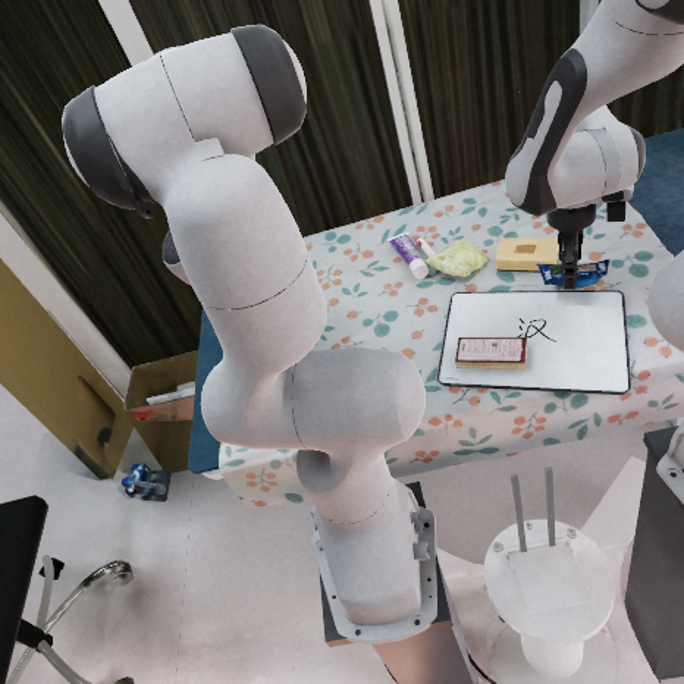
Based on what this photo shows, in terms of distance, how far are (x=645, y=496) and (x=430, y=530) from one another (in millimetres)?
406

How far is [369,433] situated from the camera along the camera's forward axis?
2.051 ft

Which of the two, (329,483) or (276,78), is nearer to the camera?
(276,78)

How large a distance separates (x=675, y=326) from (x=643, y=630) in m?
0.97

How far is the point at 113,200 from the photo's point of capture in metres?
0.51

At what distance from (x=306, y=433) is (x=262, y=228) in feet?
0.81

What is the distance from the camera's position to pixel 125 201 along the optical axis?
1.659ft

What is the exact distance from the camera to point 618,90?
68.7cm

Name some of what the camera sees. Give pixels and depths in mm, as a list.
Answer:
- whiteboard (558, 354): 1063 mm

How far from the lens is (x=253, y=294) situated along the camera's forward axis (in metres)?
0.50

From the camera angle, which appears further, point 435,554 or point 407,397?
point 435,554

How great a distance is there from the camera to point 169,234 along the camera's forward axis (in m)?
0.89

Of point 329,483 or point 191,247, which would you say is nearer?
point 191,247

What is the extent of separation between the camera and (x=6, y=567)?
139.8 cm

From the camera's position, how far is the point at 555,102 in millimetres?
729

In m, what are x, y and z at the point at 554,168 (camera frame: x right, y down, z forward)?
(0.276, -0.231, 0.808)

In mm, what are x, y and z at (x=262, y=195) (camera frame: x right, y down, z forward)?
(-65, -118, 474)

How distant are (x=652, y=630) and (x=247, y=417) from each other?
105.2 cm
